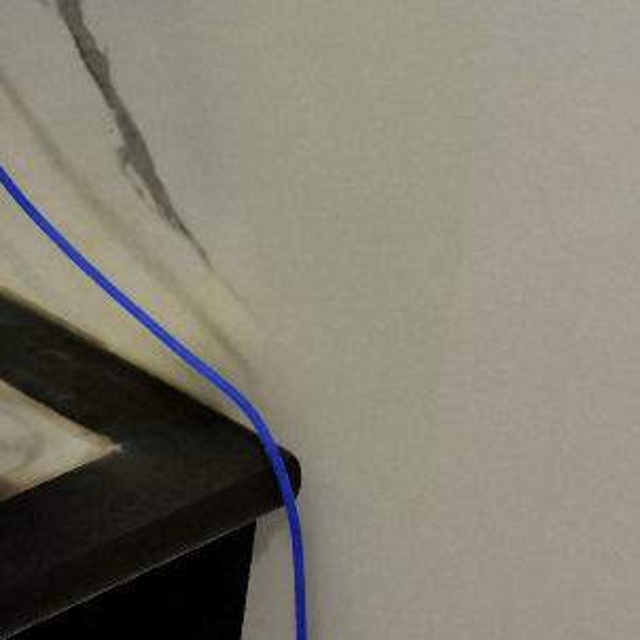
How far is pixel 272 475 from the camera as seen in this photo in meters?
3.268

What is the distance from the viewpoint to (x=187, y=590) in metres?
3.371

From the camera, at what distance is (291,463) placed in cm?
328.2

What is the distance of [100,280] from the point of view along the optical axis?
3.280 meters

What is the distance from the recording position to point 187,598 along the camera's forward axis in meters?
3.374

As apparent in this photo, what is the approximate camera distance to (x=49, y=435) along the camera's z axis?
3.272 m

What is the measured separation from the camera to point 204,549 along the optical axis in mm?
3347

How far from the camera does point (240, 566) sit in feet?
10.951
